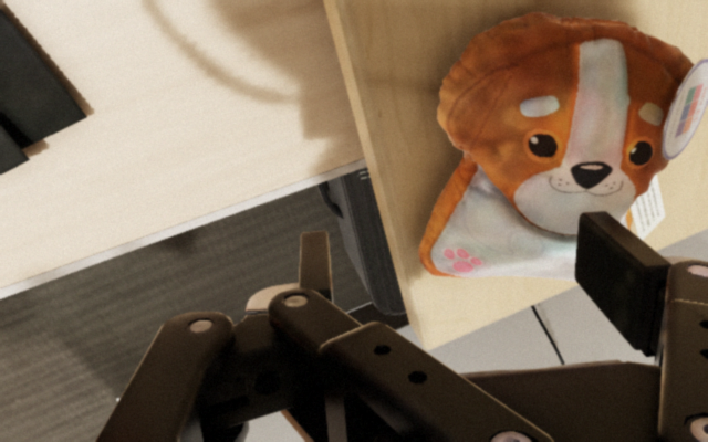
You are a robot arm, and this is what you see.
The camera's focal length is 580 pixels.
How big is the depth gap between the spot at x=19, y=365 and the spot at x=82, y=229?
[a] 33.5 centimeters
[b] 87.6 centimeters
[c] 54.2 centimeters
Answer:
b
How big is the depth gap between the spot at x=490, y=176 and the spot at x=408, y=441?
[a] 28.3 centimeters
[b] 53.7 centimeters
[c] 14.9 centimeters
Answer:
c
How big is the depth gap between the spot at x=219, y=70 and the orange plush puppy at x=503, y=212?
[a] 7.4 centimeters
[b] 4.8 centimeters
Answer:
b
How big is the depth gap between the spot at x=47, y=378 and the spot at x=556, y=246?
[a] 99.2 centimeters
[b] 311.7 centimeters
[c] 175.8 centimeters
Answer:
a
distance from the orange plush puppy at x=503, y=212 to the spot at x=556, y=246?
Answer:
2.5 centimeters
